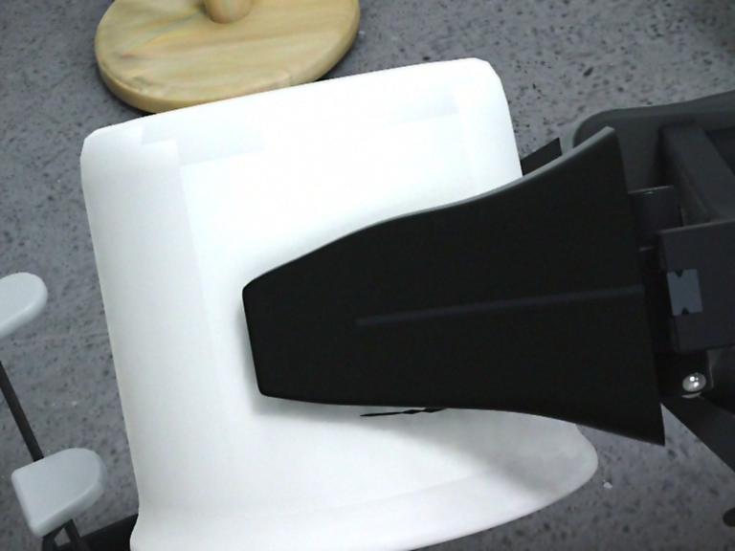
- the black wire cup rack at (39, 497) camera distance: 18.2 inches
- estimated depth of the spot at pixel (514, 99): 31.7 inches
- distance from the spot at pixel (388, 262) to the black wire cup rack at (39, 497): 7.2 inches
